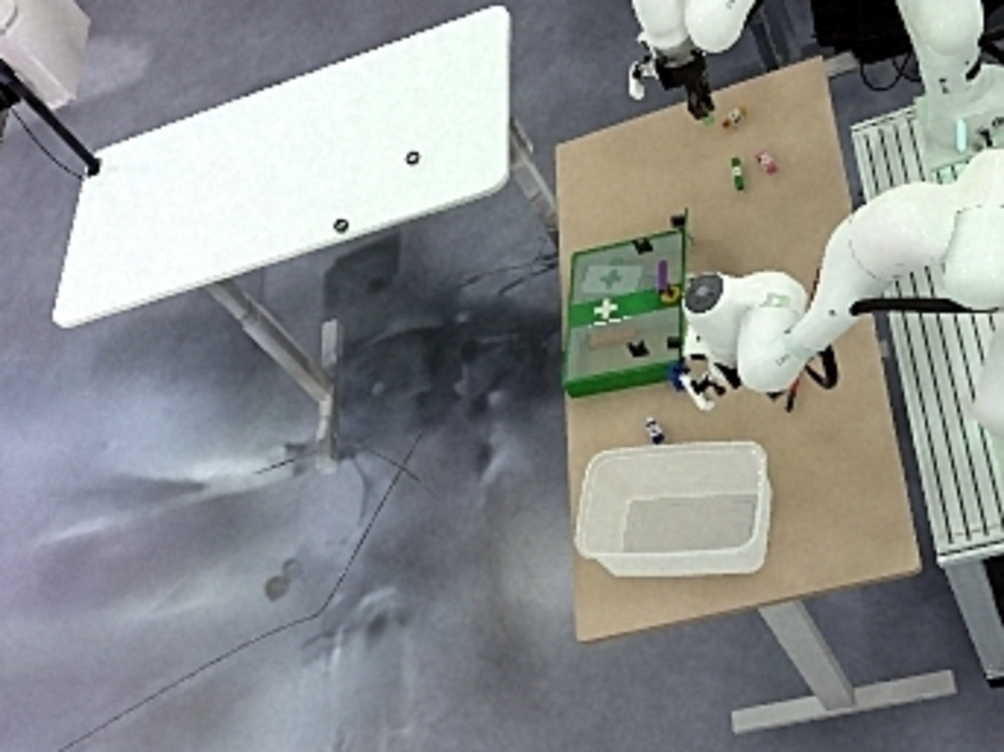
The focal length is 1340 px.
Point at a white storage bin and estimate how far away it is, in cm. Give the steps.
Position in the image: (648, 513)
Endpoints: (579, 509), (769, 509)
Size in the image = 769 - 579 = 190 px
Real size ~ 33.0 cm
Distance from the camera = focal length * real size / size in the image = 1340 * 33.0 / 190 = 232.7 cm
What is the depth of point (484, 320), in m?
3.993
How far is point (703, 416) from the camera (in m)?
2.444
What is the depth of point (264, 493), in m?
4.014
